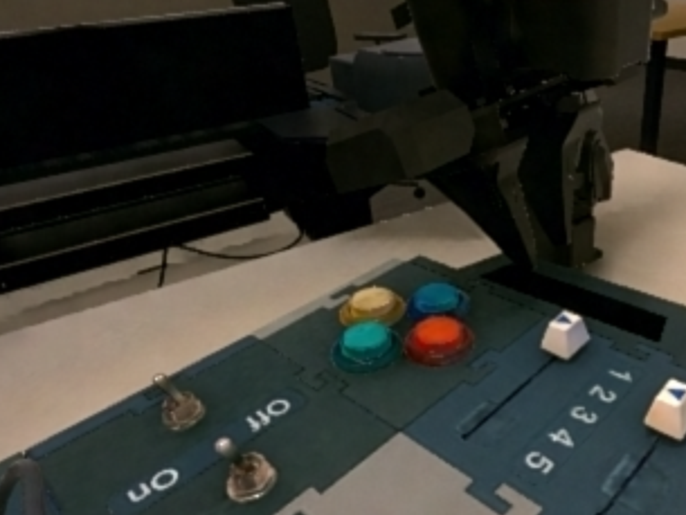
[request] Find the real distance, not the image one, between the spot at pixel (444,374) and the spot at pixel (336,118). In cm, please.
[reply] approximately 40.8 centimeters
[request] how far away is the spot at pixel (558,205) from the camera in this shot
In cm, please.
[reply] approximately 30.0 centimeters
[request] The spot at pixel (439,169) is how far from the spot at pixel (403,493), in cm?
[reply] approximately 14.4 centimeters
[request] Depth-wise, how much farther is the spot at pixel (336,118) than the spot at pixel (439,169), in cm?
[reply] approximately 33.4 centimeters
